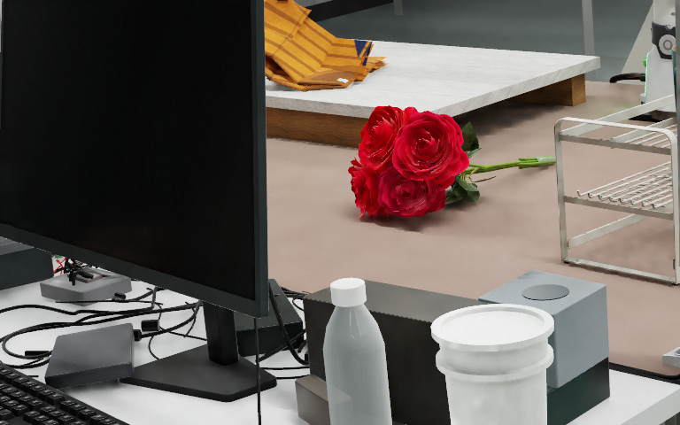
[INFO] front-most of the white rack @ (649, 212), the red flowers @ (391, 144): The white rack
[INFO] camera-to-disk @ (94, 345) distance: 1.90 m
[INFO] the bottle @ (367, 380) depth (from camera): 1.55 m
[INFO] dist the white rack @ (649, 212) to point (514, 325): 0.52 m
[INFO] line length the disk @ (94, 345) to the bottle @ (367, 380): 0.46 m
